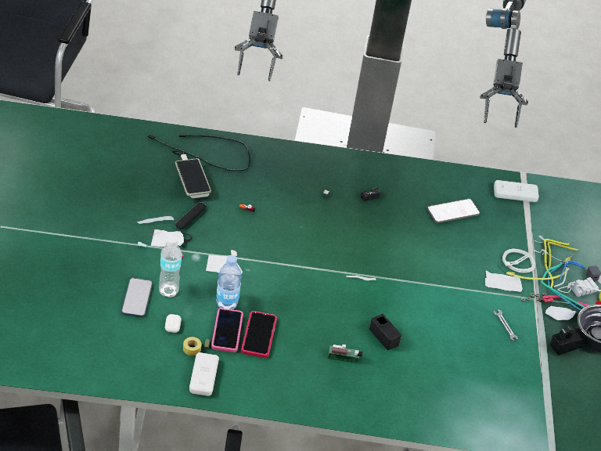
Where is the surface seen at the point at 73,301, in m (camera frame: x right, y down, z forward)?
(-0.681, 0.229, 4.214)

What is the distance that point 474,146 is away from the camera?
6161 mm

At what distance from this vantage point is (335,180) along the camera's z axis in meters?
4.752

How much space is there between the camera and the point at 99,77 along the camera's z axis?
20.355ft

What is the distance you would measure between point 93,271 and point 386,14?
1.431 m

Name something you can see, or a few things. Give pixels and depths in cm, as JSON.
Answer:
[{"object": "white cap water bottle", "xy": [171, 255], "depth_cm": 415.0}, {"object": "white paper note", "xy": [502, 281], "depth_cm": 448.8}, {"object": "pink phone", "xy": [222, 330], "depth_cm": 418.2}, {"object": "grey phone", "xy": [133, 303], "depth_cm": 422.5}, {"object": "red phone", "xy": [263, 323], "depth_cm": 422.1}, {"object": "white cable coil", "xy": [510, 250], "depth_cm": 459.0}]

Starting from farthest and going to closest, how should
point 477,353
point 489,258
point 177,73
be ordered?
point 177,73 → point 489,258 → point 477,353

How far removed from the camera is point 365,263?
4479 mm

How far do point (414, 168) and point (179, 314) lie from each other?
108.3 cm

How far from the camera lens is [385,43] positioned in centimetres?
501.5

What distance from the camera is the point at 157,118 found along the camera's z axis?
238.01 inches

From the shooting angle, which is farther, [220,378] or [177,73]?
[177,73]

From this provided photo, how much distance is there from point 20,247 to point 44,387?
0.567 metres

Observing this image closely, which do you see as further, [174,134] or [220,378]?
[174,134]

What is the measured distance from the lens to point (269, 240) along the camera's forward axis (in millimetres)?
4503

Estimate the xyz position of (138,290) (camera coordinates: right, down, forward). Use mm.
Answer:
(-494, 197, 4266)

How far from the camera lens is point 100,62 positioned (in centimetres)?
628.2

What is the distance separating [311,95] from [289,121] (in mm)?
224
